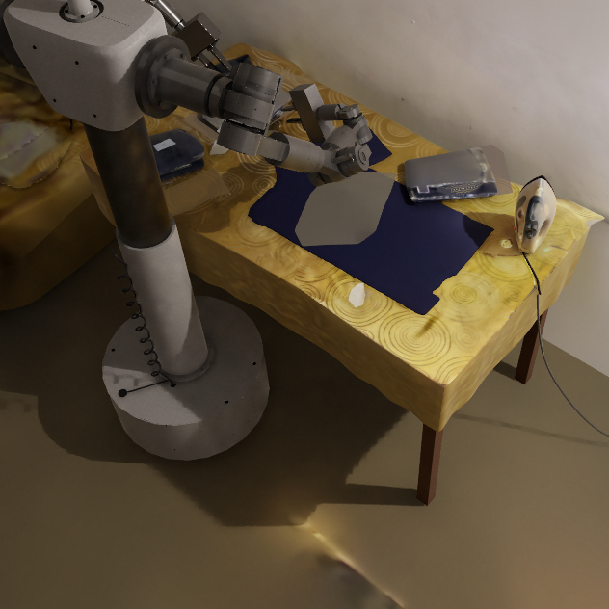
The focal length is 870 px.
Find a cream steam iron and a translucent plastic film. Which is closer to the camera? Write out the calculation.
Cream steam iron: pixel (534, 199), depth ≈ 225.5 cm
Translucent plastic film: pixel (211, 182), depth ≈ 254.9 cm
Compare the depths: 225.5 < 254.9
Closer: cream steam iron
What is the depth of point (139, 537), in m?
2.709
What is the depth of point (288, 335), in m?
3.202
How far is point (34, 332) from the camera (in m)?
3.187
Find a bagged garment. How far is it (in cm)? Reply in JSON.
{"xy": [487, 168], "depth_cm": 259.1}
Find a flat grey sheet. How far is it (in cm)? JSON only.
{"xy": [334, 212], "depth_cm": 244.8}
